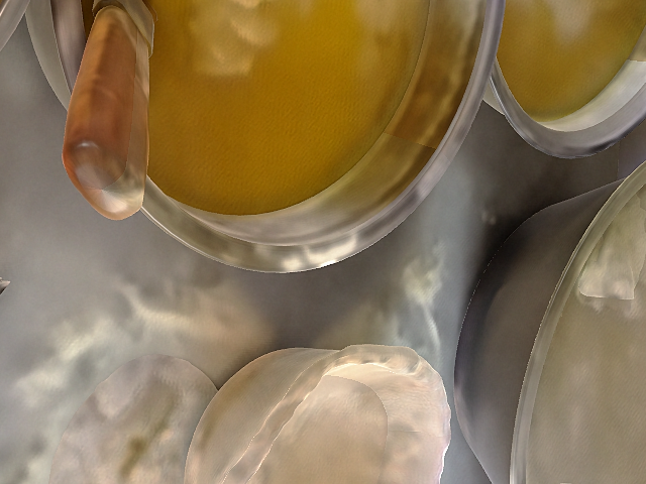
The distance from the camera to the point at (371, 387) is 0.518 metres.
Measured in 3D, the distance from the utensil at (110, 113) to the point at (457, 395) is 0.431 metres.
Between the point at (321, 53) and the point at (371, 387), the distance is 0.200 metres.
In camera coordinates, the utensil at (110, 113) has a depth of 0.254 metres.
